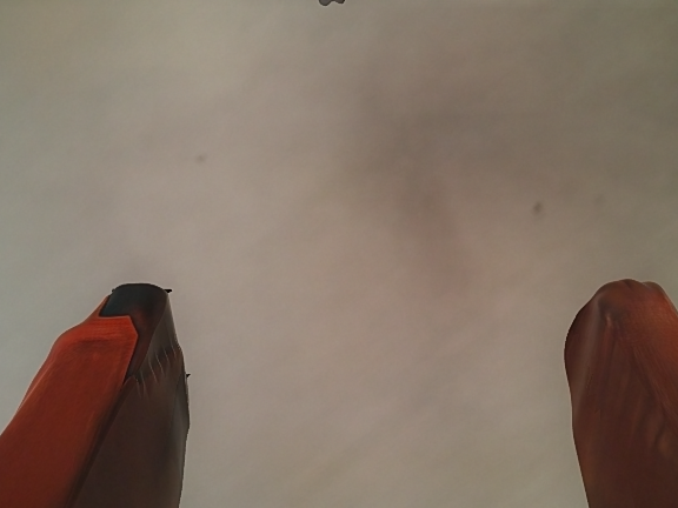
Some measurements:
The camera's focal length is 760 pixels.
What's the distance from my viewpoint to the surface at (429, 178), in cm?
About 12.7cm.
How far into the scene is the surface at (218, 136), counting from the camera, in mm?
About 125mm.
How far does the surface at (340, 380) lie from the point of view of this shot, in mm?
About 140mm.
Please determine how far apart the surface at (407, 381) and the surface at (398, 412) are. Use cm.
About 0.7cm.
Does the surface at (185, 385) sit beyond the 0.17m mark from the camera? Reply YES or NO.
NO.
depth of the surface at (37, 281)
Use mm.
About 134mm.
